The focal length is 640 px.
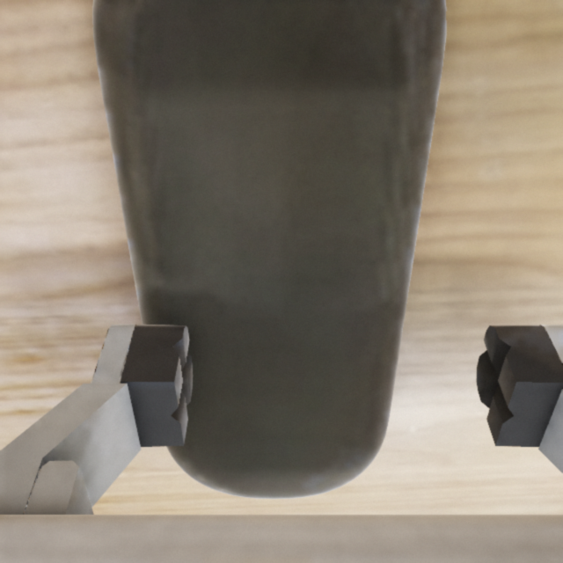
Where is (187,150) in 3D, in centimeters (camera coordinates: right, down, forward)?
(-1.7, -2.4, 11.8)

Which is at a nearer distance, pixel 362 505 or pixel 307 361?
pixel 307 361

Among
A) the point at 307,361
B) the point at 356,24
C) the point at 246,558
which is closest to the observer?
the point at 246,558

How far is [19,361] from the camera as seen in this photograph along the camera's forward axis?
199 mm

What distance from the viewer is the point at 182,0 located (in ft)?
0.335

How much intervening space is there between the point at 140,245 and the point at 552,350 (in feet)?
0.272

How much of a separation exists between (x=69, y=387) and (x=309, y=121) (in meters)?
0.132

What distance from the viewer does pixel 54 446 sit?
9.8 centimetres

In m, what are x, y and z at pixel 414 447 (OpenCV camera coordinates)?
(0.046, 0.058, 0.223)

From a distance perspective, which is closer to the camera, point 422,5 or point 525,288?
point 422,5

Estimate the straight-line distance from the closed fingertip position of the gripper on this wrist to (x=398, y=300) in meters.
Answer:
0.022

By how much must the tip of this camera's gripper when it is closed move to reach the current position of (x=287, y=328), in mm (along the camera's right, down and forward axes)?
(-10, -2, 13)

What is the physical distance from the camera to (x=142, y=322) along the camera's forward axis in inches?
5.95

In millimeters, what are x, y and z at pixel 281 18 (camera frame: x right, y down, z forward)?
(0, -43, 104)

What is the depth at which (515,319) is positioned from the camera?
187 mm

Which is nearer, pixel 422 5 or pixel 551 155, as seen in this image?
pixel 422 5

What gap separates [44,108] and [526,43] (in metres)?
0.110

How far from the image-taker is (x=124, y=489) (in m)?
0.238

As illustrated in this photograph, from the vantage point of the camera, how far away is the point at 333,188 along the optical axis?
0.402ft

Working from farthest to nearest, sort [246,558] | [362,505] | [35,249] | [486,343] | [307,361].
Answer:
[362,505]
[35,249]
[307,361]
[486,343]
[246,558]

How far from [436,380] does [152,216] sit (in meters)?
0.115

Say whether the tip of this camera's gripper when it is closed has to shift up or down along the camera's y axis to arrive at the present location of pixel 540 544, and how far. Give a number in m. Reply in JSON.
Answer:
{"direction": "down", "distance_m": 0.019}

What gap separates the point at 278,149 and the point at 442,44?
0.112 feet

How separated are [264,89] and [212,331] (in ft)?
0.188

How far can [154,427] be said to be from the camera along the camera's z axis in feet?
0.387

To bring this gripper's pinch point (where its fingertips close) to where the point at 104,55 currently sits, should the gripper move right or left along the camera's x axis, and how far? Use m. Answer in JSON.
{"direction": "left", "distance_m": 0.042}

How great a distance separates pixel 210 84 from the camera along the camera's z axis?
0.110 m
